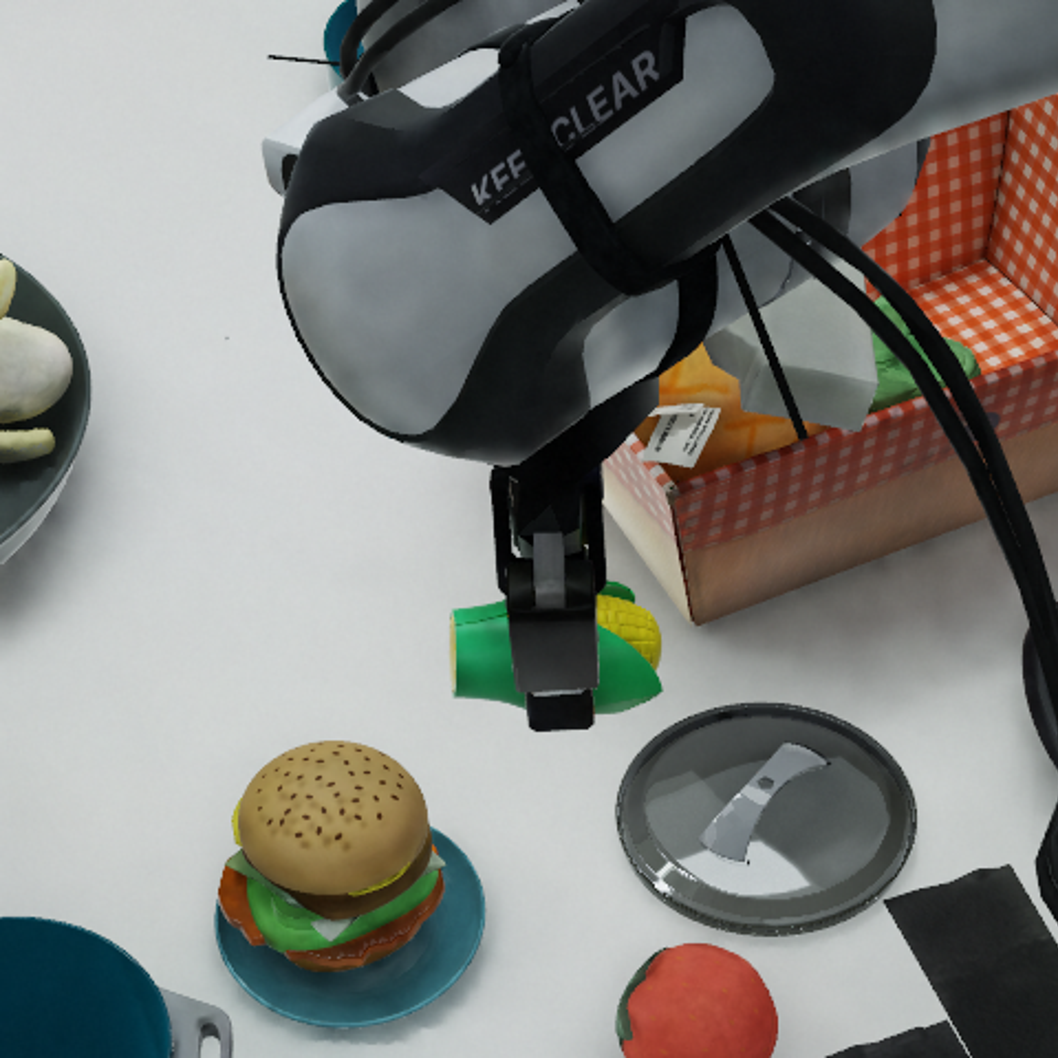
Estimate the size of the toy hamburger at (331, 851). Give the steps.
True size ≈ 8.1 cm
Endpoints: (331, 740), (331, 972)
Size in pixels = 972 − 740 = 232 px
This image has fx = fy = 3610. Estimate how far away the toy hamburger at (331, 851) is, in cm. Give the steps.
Distance = focal length × true size / size in pixels = 3610 × 8.1 / 232 = 126.0 cm
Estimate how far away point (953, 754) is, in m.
1.362
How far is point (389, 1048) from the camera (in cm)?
125.7
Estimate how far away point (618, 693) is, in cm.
118.9
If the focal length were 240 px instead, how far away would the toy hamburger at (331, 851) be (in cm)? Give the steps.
Distance = focal length × true size / size in pixels = 240 × 8.1 / 232 = 8.4 cm
